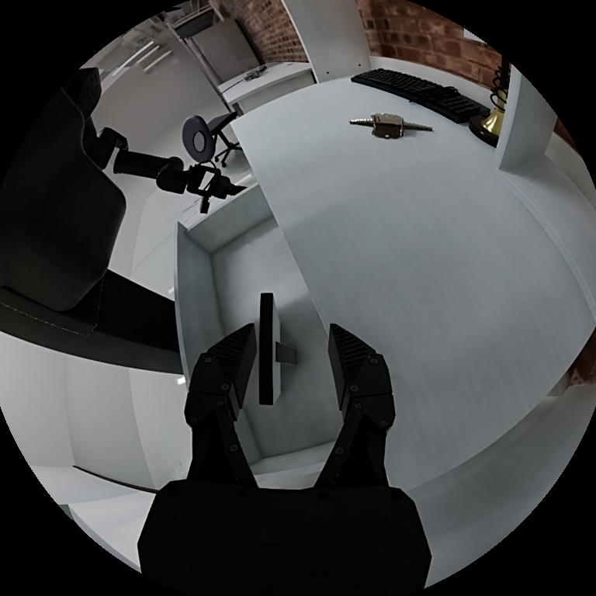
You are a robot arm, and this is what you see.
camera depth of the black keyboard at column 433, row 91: 0.287 m
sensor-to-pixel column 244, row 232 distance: 0.543 m
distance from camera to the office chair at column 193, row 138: 1.307 m
